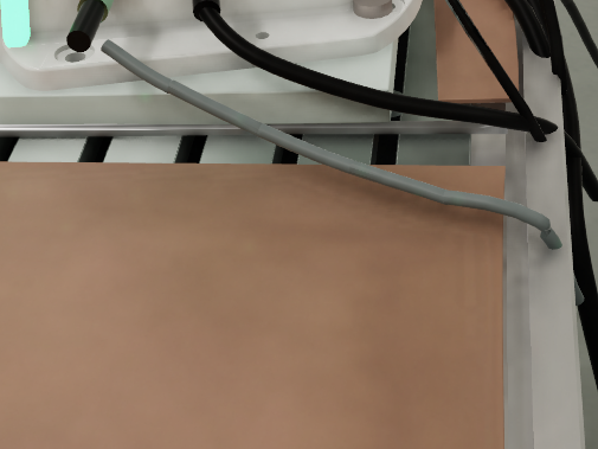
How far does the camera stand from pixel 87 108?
649mm

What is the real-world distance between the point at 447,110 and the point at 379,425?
17.3 cm

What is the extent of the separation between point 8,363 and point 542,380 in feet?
0.583

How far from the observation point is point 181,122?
648mm

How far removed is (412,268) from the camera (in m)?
0.560

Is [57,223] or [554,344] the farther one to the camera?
[57,223]

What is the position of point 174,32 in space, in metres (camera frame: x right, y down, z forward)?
(-0.052, -0.081, 0.663)

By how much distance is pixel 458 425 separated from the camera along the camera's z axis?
0.490 meters

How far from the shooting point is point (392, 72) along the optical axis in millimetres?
654

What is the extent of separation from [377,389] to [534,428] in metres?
0.052

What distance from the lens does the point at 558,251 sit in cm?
57.3

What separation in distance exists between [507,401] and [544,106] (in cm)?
19.0

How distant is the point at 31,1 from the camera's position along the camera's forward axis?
2.149 ft

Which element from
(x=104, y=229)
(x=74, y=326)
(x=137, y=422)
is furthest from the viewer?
(x=104, y=229)

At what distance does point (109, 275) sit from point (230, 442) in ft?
0.339

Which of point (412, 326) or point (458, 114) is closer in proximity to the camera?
point (412, 326)

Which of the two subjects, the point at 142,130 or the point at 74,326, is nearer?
the point at 74,326

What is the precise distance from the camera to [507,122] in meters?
0.629

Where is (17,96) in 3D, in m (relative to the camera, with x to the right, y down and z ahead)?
(-0.115, -0.052, 0.649)

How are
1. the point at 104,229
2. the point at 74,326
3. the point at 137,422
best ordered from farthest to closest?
the point at 104,229
the point at 74,326
the point at 137,422

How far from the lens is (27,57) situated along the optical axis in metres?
0.654

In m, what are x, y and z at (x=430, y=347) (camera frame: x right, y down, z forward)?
(0.044, 0.041, 0.523)

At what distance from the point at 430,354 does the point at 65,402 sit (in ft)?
0.393
